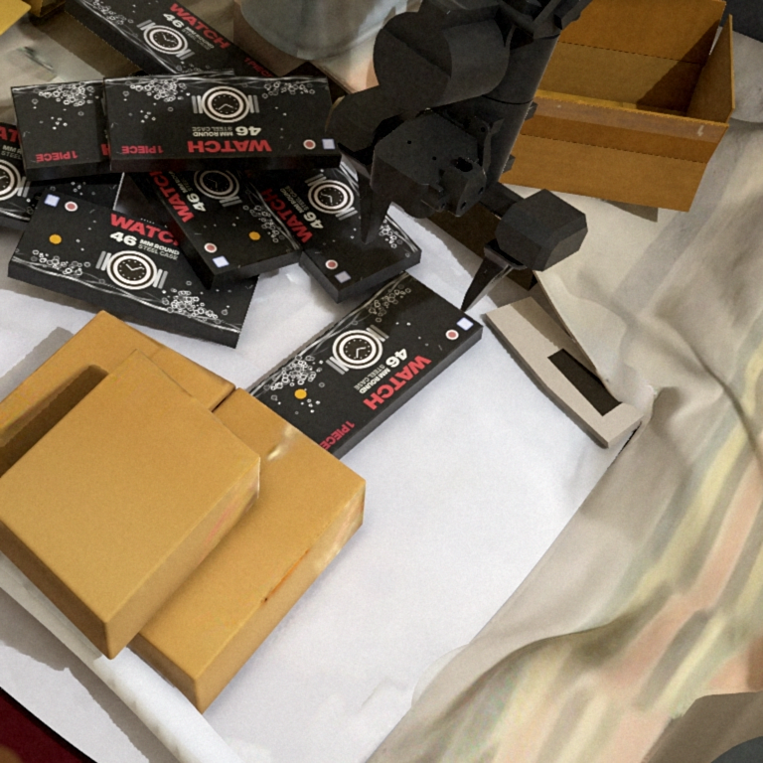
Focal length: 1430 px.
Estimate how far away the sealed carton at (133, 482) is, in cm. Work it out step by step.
True size ≈ 15.4 cm
Edge pixels: (38, 589), (203, 406)
Apparent size = √((203 − 38)² + (589 − 406)²) = 246 px
Distance from the camera = focal length × true size ÷ apparent size = 1430 × 15.4 ÷ 246 = 89.5 cm
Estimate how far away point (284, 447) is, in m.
0.983
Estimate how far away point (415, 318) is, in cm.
111.1
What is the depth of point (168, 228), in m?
1.127
